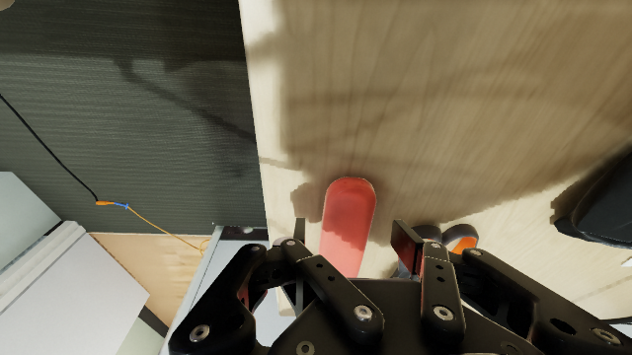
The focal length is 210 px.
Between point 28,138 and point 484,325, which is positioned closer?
point 484,325

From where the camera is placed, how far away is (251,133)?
96.1 cm

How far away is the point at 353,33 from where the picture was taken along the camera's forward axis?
102 millimetres

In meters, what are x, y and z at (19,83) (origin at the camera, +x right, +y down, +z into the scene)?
(-1.160, -0.369, 0.821)

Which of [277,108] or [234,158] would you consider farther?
[234,158]

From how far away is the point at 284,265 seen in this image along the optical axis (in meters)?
0.11

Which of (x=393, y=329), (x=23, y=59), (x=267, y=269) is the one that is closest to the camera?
(x=393, y=329)

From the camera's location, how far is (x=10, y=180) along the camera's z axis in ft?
3.51

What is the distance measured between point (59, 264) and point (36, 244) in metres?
0.16

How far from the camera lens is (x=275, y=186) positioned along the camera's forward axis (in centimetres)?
16.1

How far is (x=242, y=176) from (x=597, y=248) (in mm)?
1126

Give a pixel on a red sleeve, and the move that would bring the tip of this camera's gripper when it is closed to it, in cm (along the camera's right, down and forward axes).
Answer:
[351,215], offset (0.1, -1.2, -1.2)

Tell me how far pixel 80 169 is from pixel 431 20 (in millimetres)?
1592

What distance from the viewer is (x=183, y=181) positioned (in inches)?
44.55

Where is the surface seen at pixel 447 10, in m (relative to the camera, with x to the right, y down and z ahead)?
(0.061, -0.077, 0.097)

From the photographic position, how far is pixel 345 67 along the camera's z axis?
0.363 ft

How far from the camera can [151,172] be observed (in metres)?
1.09

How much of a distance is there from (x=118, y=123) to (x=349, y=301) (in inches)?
49.59
